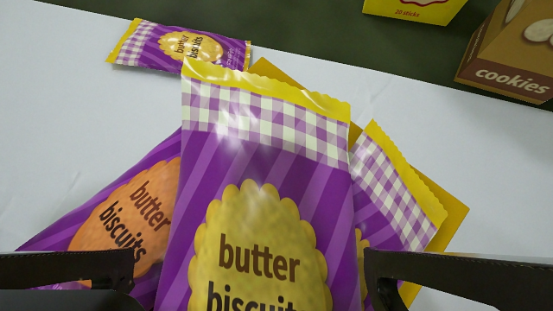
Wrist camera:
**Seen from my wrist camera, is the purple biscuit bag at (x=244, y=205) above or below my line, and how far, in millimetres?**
23mm up

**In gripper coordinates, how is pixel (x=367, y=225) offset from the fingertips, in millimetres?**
56mm to the right, then 9mm up, then 21mm forward

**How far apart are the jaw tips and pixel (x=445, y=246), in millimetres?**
115mm

